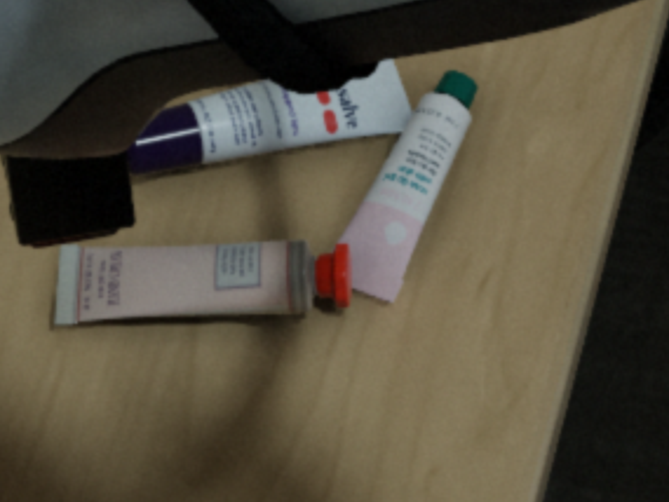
Operator: From the camera, how far is the small white tube near (411, 160)?
Robot: 168cm from the camera.
Operator: camera distance: the pink tube near (118, 268) less than the spot at pixel (59, 224)? Answer yes or no.
Robot: no
Operator: Where along the depth axis is the spot at pixel (595, 456), counting from the camera?
Robot: 253cm.
Operator: Between the spot at pixel (5, 409) and the spot at pixel (146, 19), what's closest to the camera?
Robot: The spot at pixel (146, 19) is closer.
Operator: The spot at pixel (64, 308) vs the spot at pixel (71, 226): is the first one farther from the camera? Answer yes or no.
Robot: yes
Operator: How far apart are the pink tube near (118, 268) and the small white tube near (411, 160) in real space, point to point?
Robot: It comes to 9cm.
